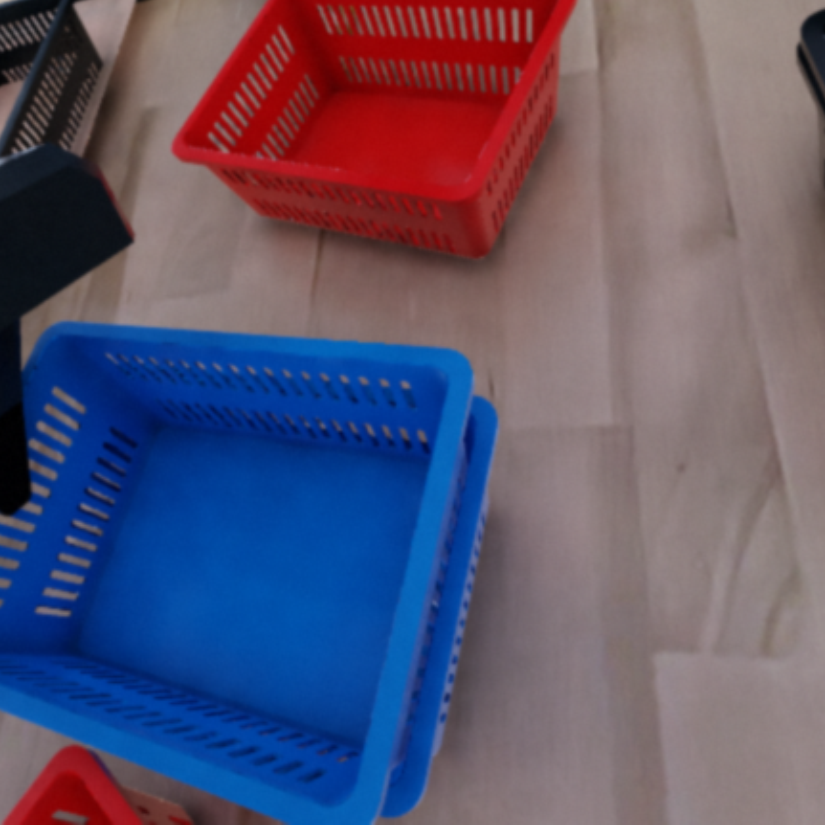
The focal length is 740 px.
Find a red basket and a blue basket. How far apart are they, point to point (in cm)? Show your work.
Red basket: pixel (399, 180), depth ~ 28.2 cm
Blue basket: pixel (452, 617), depth ~ 20.0 cm
Gap in the image plane ~ 13.8 cm
Depth gap = 28.2 - 20.0 = 8.2 cm
Total distance = sqrt(gap in the image plane**2 + depth gap**2) = sqrt(13.8**2 + 8.2**2) = 16.1 cm
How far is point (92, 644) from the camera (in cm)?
26.3
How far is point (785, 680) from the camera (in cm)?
22.0
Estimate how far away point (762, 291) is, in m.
0.278
